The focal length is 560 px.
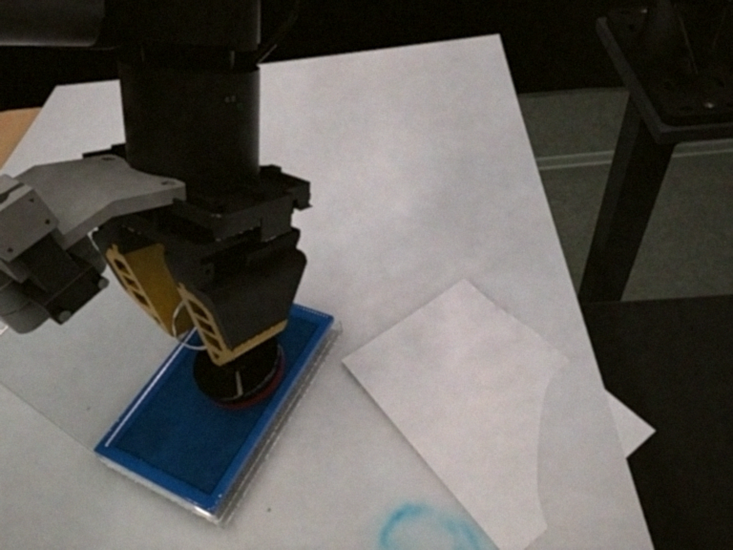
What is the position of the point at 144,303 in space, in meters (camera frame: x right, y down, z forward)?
(-0.117, 0.015, 0.295)

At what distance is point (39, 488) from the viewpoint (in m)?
0.32

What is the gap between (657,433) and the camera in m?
0.48

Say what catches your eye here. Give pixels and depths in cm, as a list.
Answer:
- white paper sheet [450, 391]: 32.7 cm

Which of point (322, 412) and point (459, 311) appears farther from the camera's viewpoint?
point (459, 311)

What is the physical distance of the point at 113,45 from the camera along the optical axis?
222mm

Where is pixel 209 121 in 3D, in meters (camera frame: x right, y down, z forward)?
(-0.062, -0.060, 0.221)

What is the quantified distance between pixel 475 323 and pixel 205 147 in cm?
20.5

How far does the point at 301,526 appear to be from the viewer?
28.9 centimetres

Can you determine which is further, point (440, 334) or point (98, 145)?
point (98, 145)

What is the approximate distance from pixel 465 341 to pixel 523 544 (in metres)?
0.12

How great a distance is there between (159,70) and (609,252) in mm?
608

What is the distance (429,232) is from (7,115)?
543mm

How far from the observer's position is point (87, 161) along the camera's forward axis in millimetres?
235

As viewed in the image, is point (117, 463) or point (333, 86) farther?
point (333, 86)

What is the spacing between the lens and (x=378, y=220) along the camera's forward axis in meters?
0.43

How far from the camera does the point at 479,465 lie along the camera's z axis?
0.974 feet

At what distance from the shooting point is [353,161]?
19.02 inches
